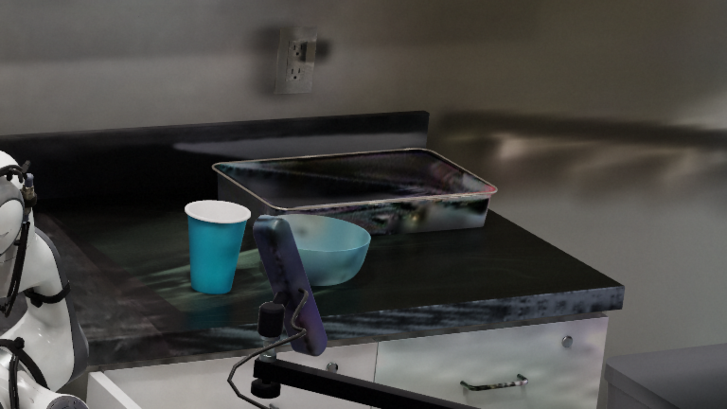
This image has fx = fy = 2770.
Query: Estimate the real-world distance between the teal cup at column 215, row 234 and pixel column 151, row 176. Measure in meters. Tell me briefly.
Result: About 0.50 meters, straight-line.
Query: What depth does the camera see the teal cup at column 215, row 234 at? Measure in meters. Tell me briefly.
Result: Close to 3.96 meters.
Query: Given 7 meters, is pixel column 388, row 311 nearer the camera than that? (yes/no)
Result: Yes.
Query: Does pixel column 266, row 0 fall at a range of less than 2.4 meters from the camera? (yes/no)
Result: No.
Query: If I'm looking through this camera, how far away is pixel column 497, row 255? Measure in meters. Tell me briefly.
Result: Close to 4.31 meters.
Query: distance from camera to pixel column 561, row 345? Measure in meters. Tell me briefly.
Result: Somewhere near 4.21 meters.
